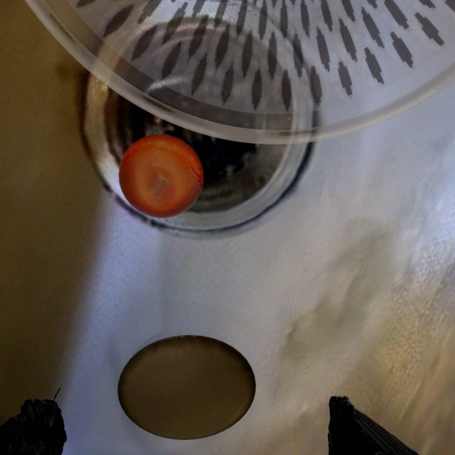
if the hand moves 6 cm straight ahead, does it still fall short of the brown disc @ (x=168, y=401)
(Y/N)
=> Y
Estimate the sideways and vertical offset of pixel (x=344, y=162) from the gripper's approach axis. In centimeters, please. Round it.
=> In the gripper's frame, pointing the fingers straight at pixel (x=344, y=162) calls for a shift of 7 cm right and 4 cm up.
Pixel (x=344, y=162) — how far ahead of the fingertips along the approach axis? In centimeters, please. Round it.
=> Approximately 13 cm.
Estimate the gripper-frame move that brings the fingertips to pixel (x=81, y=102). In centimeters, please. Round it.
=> 6 cm left, 7 cm up and 13 cm forward from the fingertips.
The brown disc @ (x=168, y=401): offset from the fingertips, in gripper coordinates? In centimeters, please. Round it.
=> The hand-frame displacement from the fingertips to the brown disc @ (x=168, y=401) is 2 cm left, 10 cm down and 11 cm forward.
